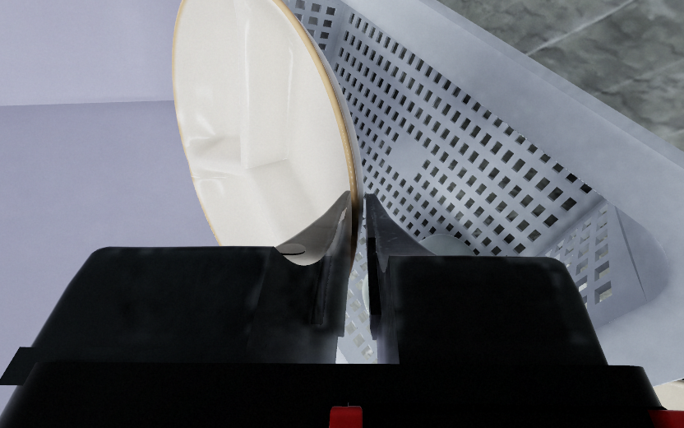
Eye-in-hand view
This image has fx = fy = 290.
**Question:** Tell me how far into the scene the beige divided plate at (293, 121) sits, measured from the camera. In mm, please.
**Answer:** 183

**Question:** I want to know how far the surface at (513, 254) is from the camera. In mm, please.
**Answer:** 225

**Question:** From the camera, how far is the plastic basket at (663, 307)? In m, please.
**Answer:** 0.080

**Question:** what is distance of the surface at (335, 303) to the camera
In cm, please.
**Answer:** 8.6

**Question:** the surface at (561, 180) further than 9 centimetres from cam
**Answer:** Yes.

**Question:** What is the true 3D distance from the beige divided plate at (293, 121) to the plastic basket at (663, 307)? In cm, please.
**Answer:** 18.2

